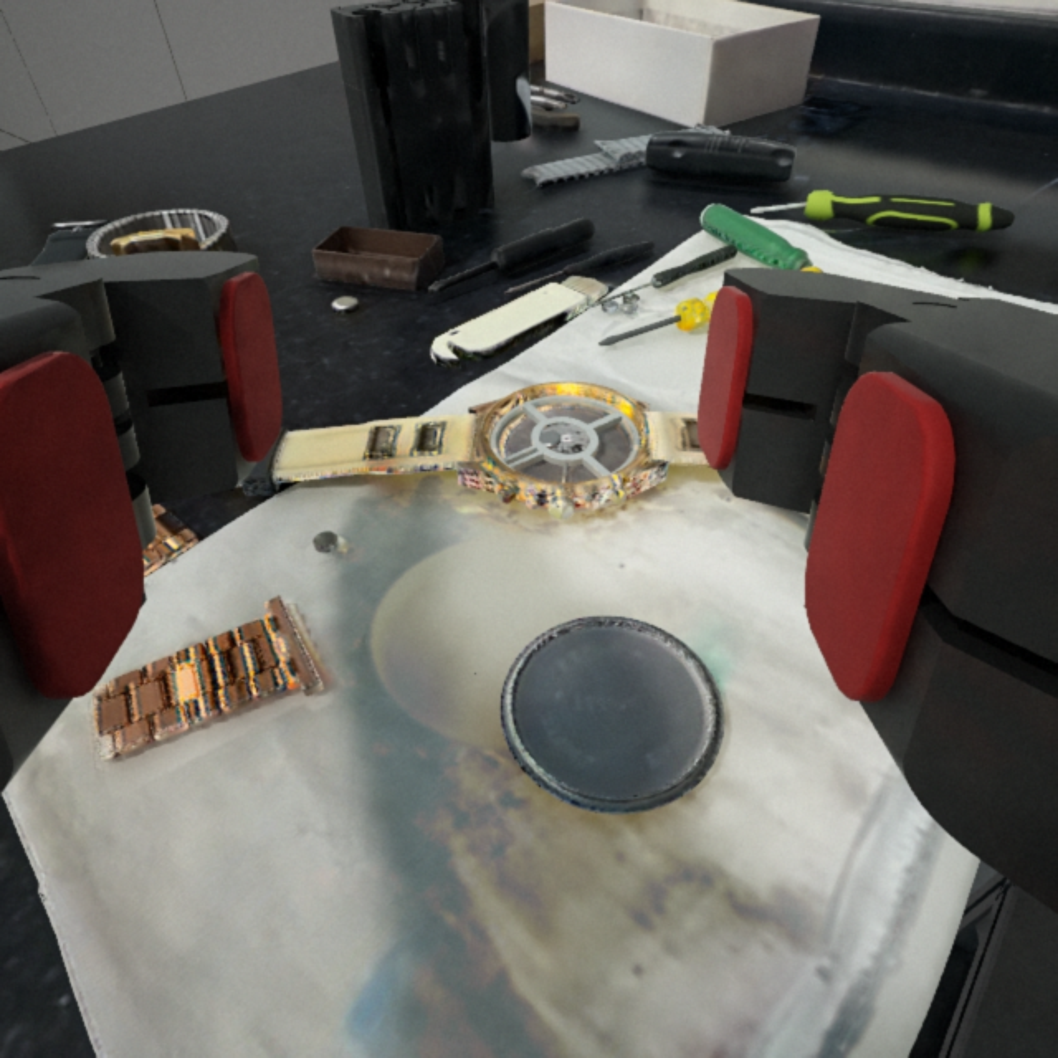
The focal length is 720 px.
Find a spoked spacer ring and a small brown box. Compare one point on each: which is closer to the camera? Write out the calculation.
Spoked spacer ring: pixel (599, 470), depth ≈ 20.1 cm
Small brown box: pixel (333, 262), depth ≈ 31.0 cm
Depths: 20.1 < 31.0
Answer: spoked spacer ring
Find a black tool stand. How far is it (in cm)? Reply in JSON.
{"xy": [374, 37], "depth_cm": 30.2}
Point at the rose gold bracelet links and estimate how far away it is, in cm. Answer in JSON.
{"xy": [174, 696], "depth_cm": 16.0}
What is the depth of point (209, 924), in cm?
13.1
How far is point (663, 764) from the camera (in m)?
0.148
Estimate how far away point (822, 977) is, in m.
0.122
